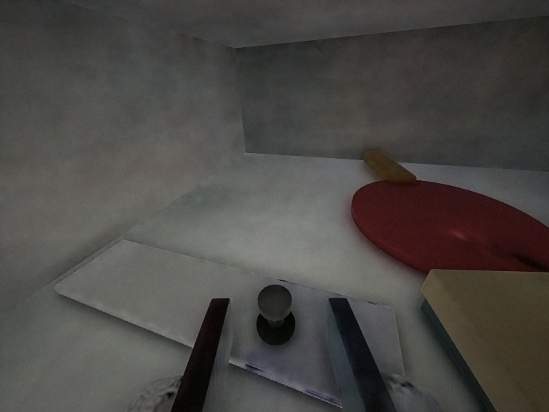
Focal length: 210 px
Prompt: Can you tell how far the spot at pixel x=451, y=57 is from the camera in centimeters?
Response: 26.2 cm

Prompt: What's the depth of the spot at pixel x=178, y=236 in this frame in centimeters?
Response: 18.7 cm

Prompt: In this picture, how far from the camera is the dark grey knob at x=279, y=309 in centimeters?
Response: 9.0 cm

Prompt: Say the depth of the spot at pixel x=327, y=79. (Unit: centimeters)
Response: 31.3 cm

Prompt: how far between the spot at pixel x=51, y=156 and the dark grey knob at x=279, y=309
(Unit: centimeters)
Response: 17.6 cm

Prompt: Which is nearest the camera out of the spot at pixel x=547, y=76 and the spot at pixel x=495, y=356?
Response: The spot at pixel x=495, y=356

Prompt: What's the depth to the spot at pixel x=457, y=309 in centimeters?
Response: 8.9 cm

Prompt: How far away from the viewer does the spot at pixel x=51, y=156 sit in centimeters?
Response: 13.8 cm

